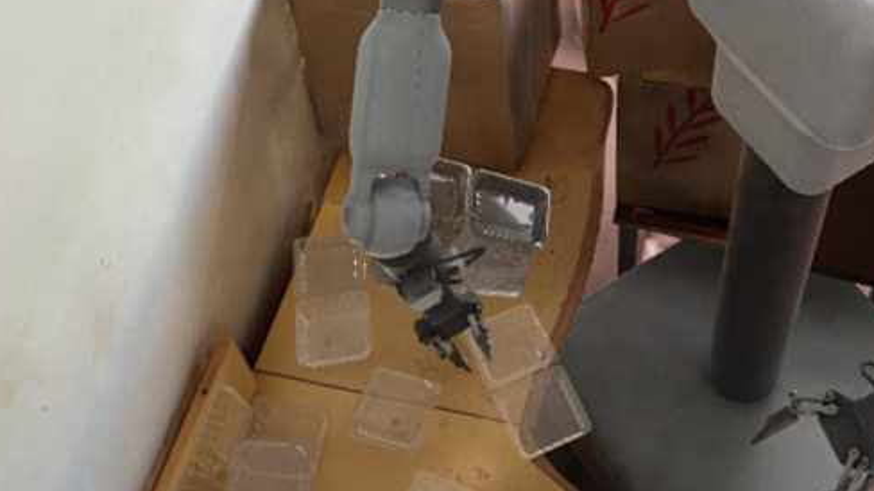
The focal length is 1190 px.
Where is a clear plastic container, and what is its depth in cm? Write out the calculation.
Pixel: (554, 413)
Opposite edges: (496, 315), (557, 446)
Span in the image = √((557 − 496)² + (446 − 315)²) = 145 px
Actual span ≈ 19.8 cm
Depth = focal length × actual span ÷ span in the image = 1190 × 19.8 ÷ 145 = 162.5 cm
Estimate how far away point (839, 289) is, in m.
2.24
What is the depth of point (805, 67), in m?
1.27
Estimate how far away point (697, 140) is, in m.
2.01
